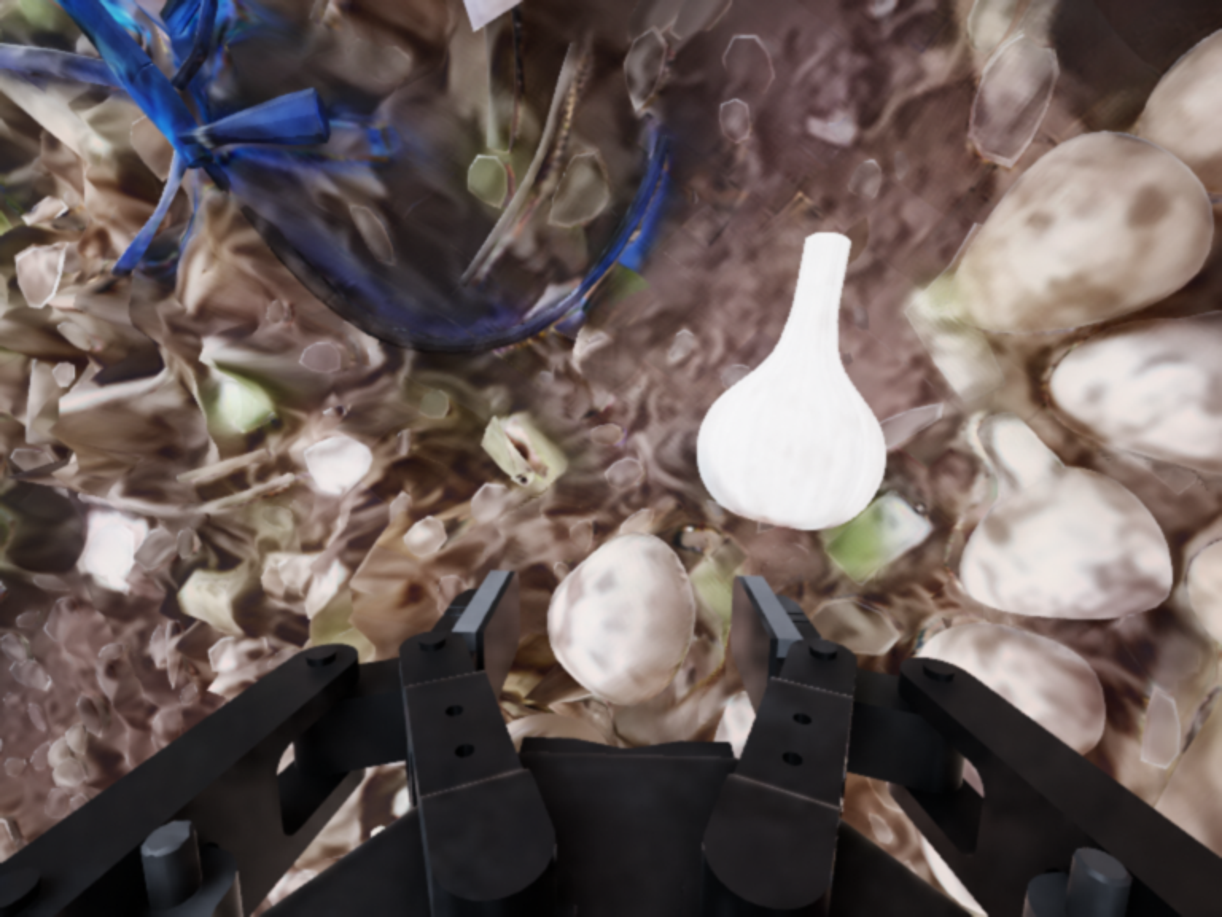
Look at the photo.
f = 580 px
gripper opening for the garlic bulb at x=619, y=605 = 0.039 meters.
